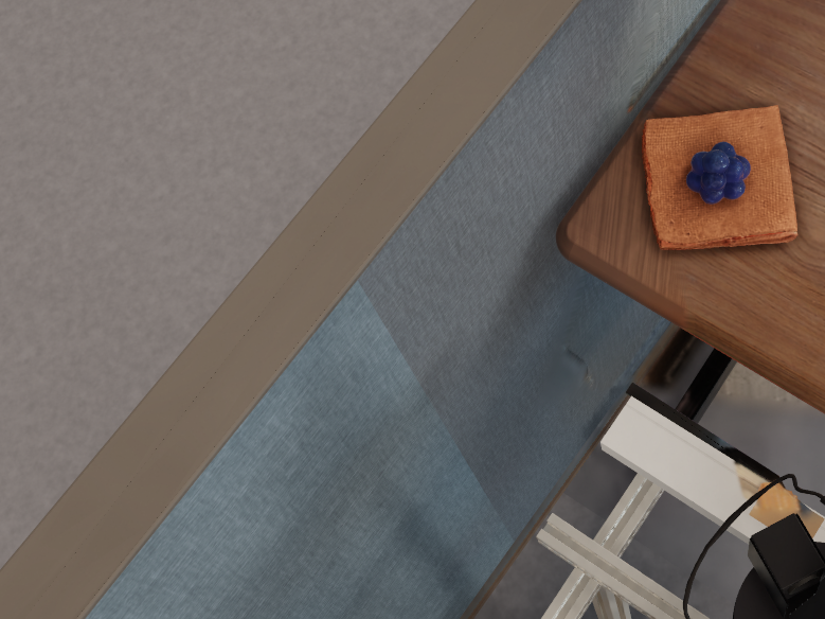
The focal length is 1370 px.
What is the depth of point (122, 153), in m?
1.844
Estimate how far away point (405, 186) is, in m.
0.815
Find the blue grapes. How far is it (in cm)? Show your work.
Pixel: (721, 167)
Edges: (696, 152), (740, 195)
Apparent size = sqrt((740 - 696)**2 + (195 - 152)**2) = 62 px
Actual size ~ 4.5 cm
Depth = focal length * actual size / apparent size = 1370 * 4.5 / 62 = 99.4 cm
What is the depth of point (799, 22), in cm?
108.6
